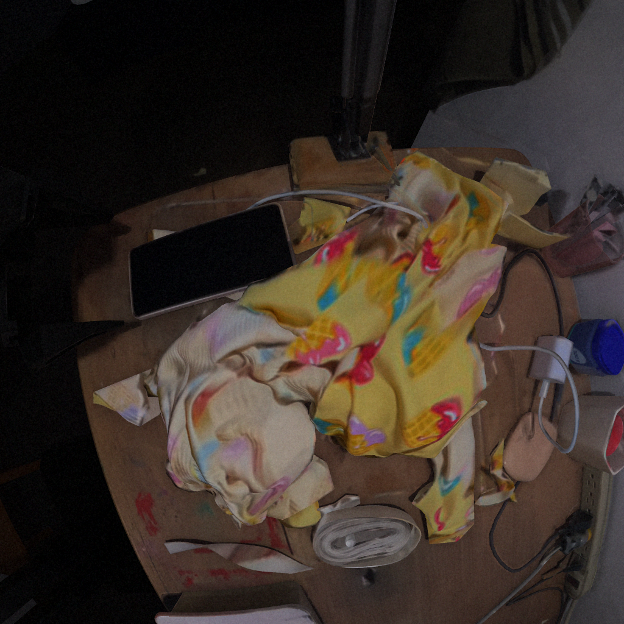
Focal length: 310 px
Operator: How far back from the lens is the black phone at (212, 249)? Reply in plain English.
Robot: Relative to the camera, the black phone at (212, 249) sits at a depth of 11.0 inches.
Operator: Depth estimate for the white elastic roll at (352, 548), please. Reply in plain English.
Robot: The picture puts the white elastic roll at (352, 548) at a depth of 9.5 inches.
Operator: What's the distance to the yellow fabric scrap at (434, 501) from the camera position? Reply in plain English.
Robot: The yellow fabric scrap at (434, 501) is at a depth of 9.5 inches.
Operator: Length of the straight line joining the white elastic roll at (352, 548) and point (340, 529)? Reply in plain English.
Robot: As the crow flies, the white elastic roll at (352, 548) to point (340, 529) is 1.1 inches.
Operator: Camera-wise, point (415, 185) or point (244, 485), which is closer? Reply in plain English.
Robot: Between point (415, 185) and point (244, 485), the one more in the foreground is point (244, 485).
